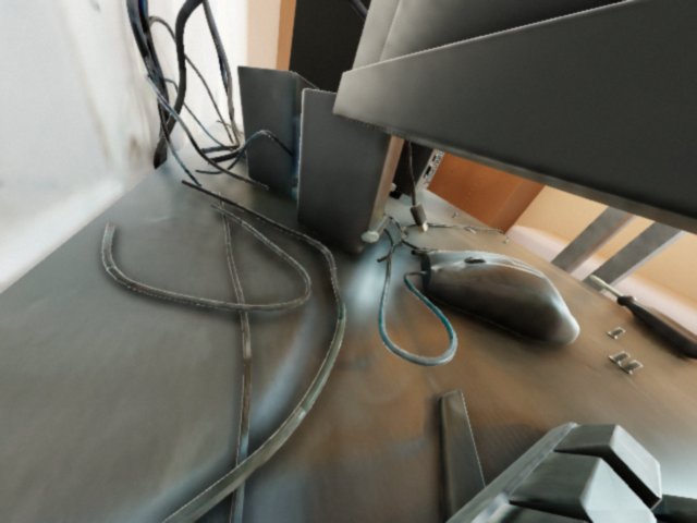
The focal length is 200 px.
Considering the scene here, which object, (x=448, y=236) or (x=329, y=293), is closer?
(x=329, y=293)

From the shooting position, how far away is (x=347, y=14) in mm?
286

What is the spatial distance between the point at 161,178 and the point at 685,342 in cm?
51.0

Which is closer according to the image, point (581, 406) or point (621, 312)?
point (581, 406)

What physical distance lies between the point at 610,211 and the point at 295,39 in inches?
35.45

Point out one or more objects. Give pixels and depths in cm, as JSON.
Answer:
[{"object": "dark grey speaker", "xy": [350, 156], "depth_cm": 13.4}, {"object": "black mouse", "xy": [514, 296], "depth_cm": 13.3}, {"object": "black cable", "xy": [191, 5], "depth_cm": 14.0}, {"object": "black screwdriver", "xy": [651, 315], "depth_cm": 21.7}]

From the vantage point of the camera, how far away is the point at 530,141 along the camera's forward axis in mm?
28

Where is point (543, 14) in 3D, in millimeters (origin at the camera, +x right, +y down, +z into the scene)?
(30, -37, 31)

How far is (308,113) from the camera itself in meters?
0.135

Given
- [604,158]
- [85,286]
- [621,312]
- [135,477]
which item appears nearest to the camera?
[604,158]

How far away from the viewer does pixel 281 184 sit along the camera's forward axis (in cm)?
21.7

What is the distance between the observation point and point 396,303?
0.136m

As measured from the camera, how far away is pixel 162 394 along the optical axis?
0.066m

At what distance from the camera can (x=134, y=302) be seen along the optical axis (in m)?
0.087

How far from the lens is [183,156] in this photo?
238 millimetres

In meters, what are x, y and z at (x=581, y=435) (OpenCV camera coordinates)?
(0.084, 0.062, 0.072)

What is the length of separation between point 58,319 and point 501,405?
188 mm

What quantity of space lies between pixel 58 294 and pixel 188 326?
5.1 cm
